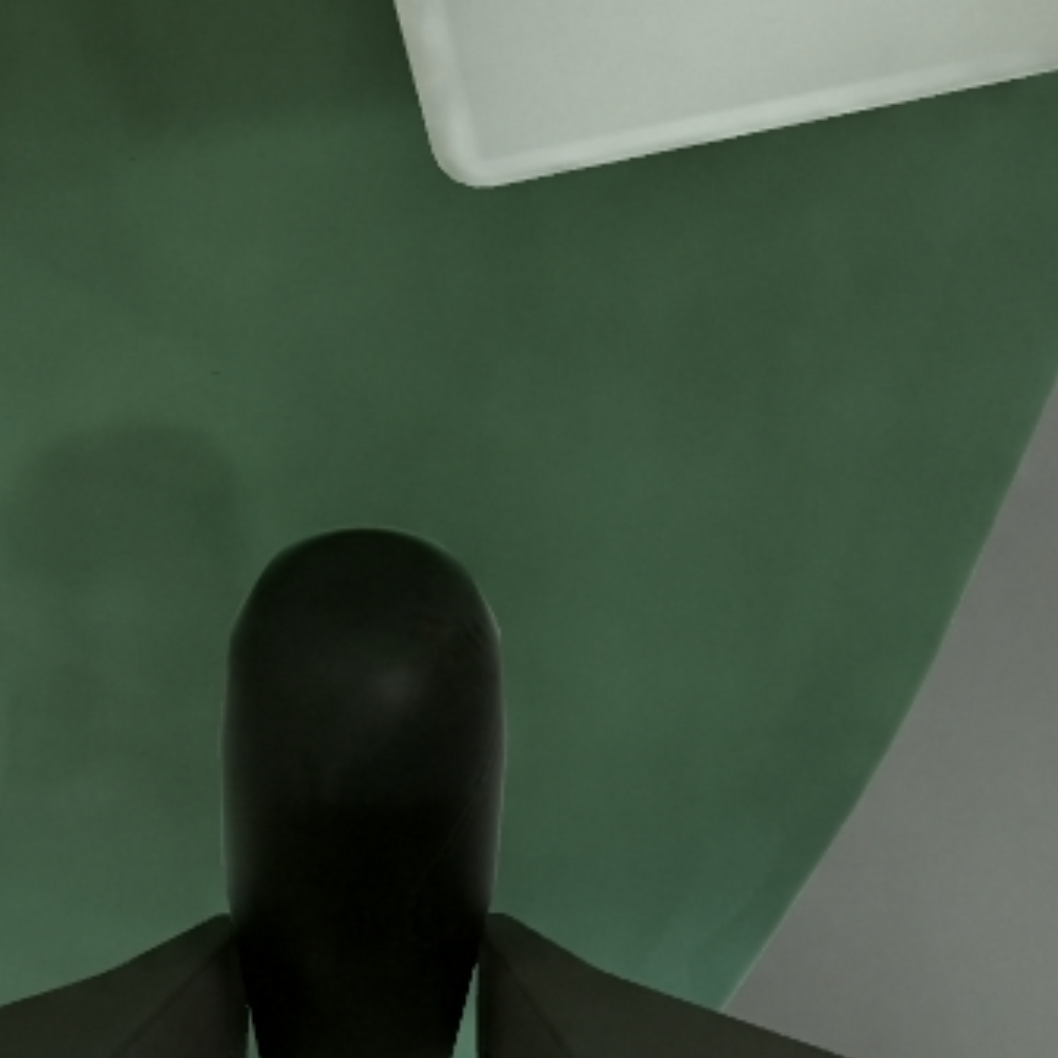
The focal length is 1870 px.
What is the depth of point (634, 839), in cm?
22.6
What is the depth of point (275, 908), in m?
0.146
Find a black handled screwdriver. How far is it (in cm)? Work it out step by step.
Pixel: (382, 961)
Edges: (220, 829), (500, 829)
Size in the image = 500 - 220 = 280 px
Physical size ≈ 2.2 cm
Distance from the camera = focal length * physical size / size in the image = 1870 * 2.2 / 280 = 14.7 cm
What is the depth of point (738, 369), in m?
0.187
